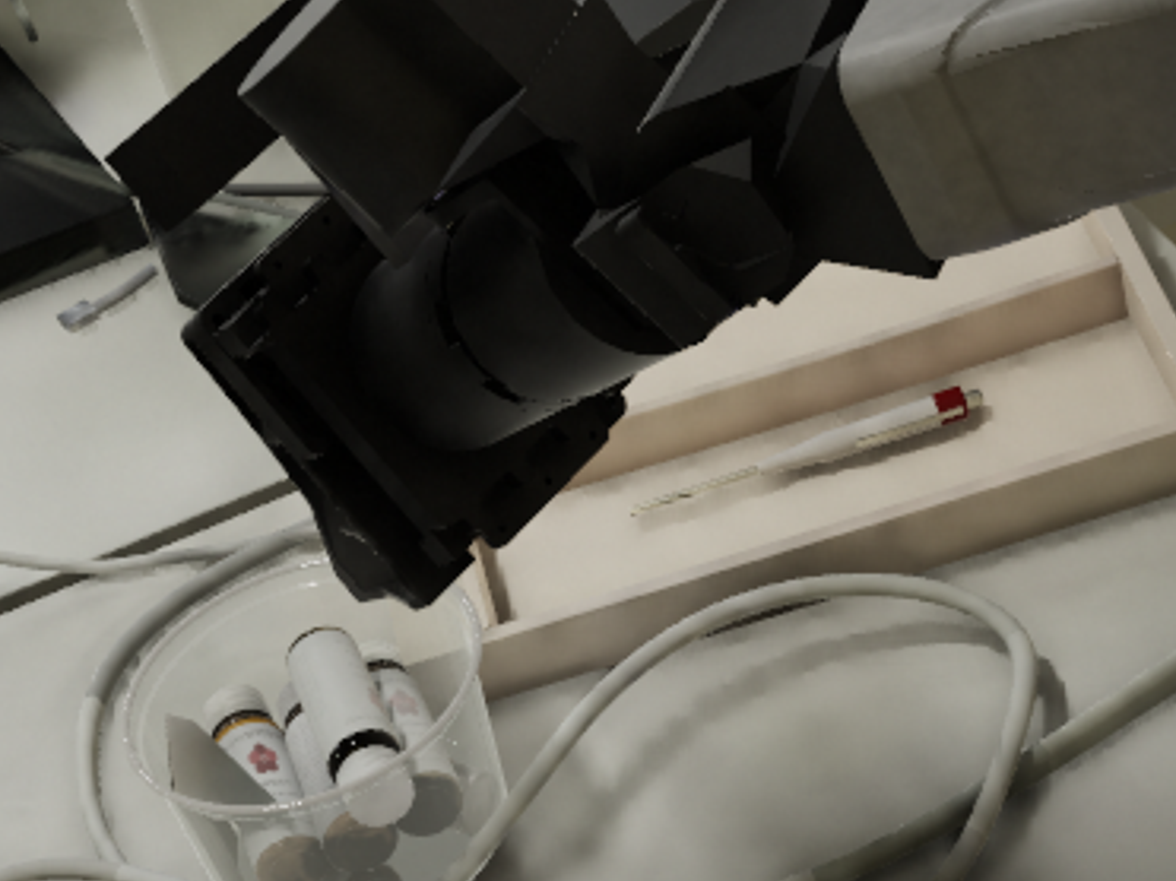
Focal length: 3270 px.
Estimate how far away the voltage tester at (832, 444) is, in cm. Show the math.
Real size ~ 12.6 cm
Endpoints: (631, 512), (982, 395)
Apparent size = sqrt((982 - 631)**2 + (512 - 395)**2) = 370 px
Depth = focal length * real size / apparent size = 3270 * 12.6 / 370 = 111.4 cm
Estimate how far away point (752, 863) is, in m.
1.000
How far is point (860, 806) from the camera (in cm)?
100.5
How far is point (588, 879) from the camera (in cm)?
101.7
